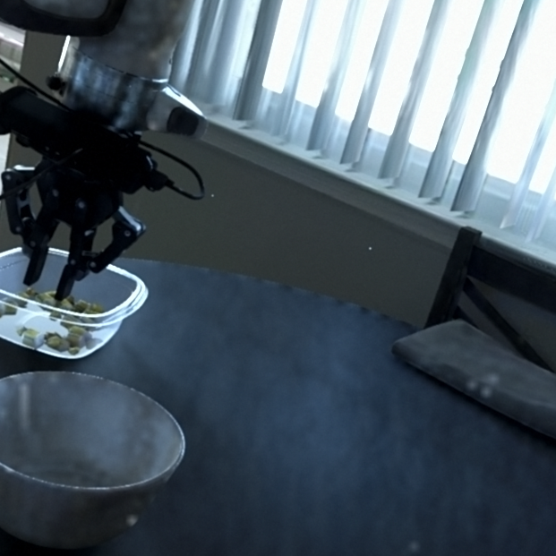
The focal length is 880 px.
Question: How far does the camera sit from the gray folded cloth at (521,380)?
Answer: That's 45 inches.

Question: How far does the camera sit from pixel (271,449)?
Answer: That's 33 inches.

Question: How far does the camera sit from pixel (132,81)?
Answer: That's 28 inches.

